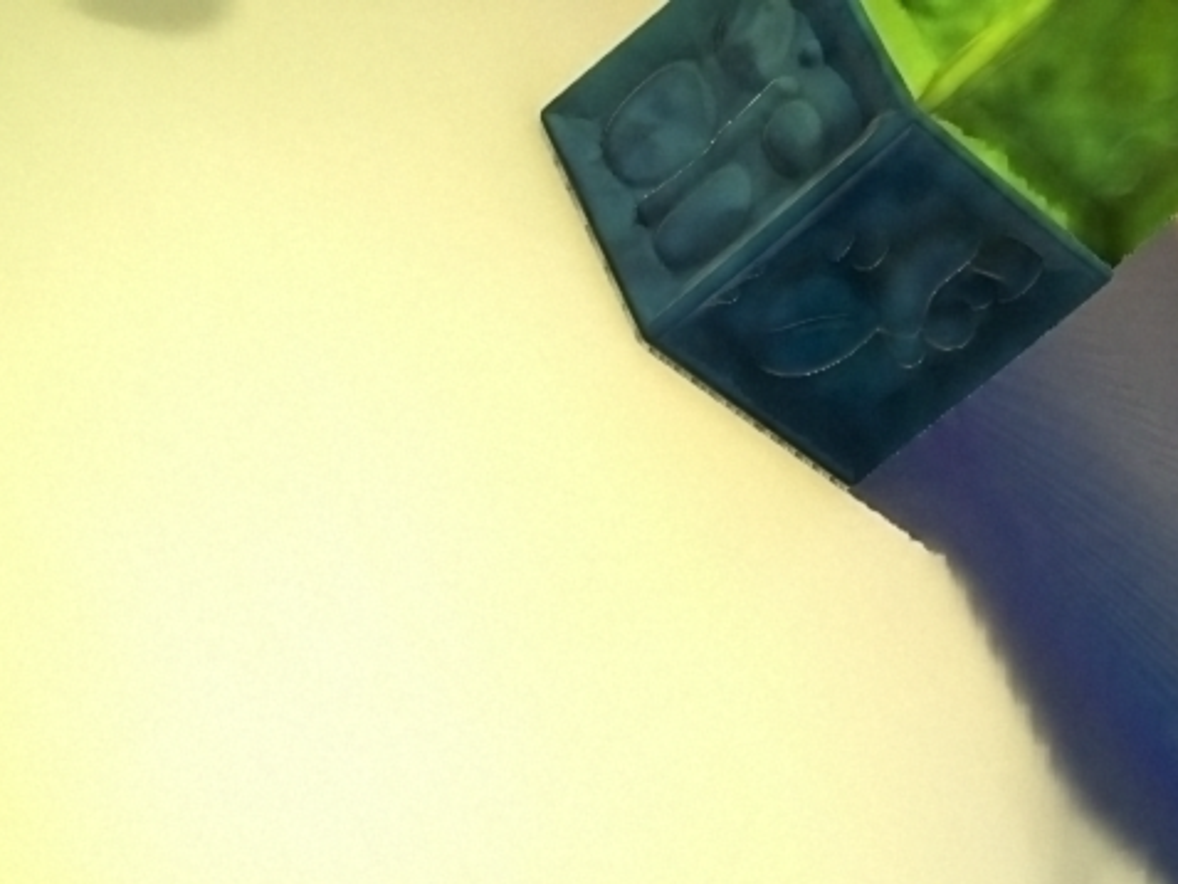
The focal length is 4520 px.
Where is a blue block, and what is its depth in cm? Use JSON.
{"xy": [702, 149], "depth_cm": 67.9}
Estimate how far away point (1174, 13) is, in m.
0.663
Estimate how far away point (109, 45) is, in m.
0.566
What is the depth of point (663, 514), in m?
0.620
